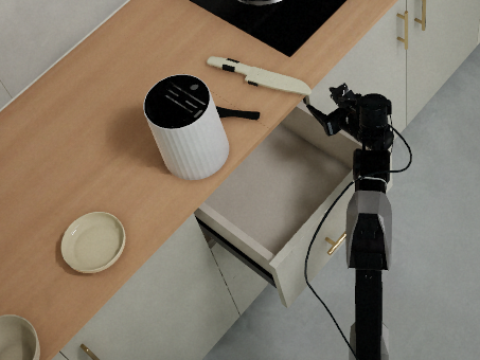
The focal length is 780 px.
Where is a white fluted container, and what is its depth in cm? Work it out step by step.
Position in the image: (192, 143)
Opposite edges: (167, 77), (204, 177)
Size in pixels = √((204 - 167)² + (177 - 77)²) = 107 px
Actual size ≈ 24.1 cm
Distance = focal length · actual size / size in pixels = 780 · 24.1 / 107 = 175.7 cm
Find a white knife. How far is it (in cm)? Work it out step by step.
Position in the image: (229, 67)
Opposite edges: (207, 59), (249, 70)
Size in pixels = √((249 - 207)² + (70 - 59)²) = 43 px
Actual size ≈ 11.1 cm
Distance = focal length · actual size / size in pixels = 780 · 11.1 / 43 = 201.3 cm
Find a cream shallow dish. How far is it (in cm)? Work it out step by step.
Position in the image: (96, 243)
Opposite edges: (61, 242), (125, 242)
Size in pixels = 125 - 61 = 64 px
Actual size ≈ 13.8 cm
Distance = focal length · actual size / size in pixels = 780 · 13.8 / 64 = 168.2 cm
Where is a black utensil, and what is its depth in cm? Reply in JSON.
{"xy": [226, 113], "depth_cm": 182.1}
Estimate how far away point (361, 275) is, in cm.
151.3
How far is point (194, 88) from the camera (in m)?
1.718
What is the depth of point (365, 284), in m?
1.519
